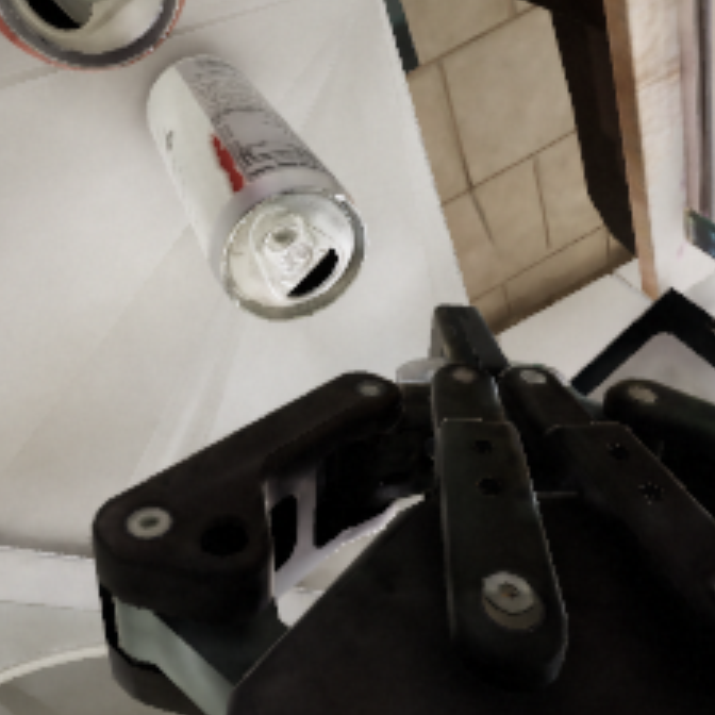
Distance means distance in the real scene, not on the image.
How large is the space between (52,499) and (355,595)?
0.446 meters

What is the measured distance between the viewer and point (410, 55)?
1000 millimetres

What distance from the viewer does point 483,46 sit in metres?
1.202

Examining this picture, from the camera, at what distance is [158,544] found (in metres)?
0.083

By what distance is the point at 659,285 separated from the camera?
588 millimetres

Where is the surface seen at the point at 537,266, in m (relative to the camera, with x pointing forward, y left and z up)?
(1.662, -0.446, 0.247)

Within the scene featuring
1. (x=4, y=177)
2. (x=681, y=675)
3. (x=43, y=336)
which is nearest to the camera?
(x=681, y=675)

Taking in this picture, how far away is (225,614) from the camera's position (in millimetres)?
82

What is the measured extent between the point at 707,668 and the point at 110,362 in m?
0.389

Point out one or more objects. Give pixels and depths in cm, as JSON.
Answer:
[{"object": "silver can", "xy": [237, 173], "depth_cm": 21.9}]

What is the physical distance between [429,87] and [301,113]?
955 mm

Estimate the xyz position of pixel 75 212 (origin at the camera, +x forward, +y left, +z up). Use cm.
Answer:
(33.9, 15.3, 8.1)

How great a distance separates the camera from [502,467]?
0.094 m

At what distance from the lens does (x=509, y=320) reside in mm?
1743

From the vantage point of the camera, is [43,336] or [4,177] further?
[43,336]

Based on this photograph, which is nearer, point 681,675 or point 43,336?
point 681,675

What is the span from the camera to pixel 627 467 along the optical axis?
9.7 cm

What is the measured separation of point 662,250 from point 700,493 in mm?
488
